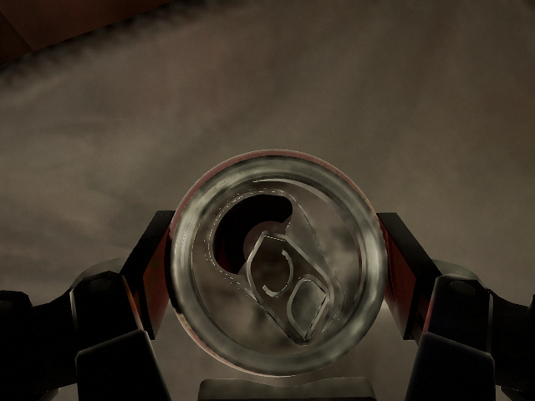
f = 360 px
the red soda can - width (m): 0.055
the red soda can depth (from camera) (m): 0.091
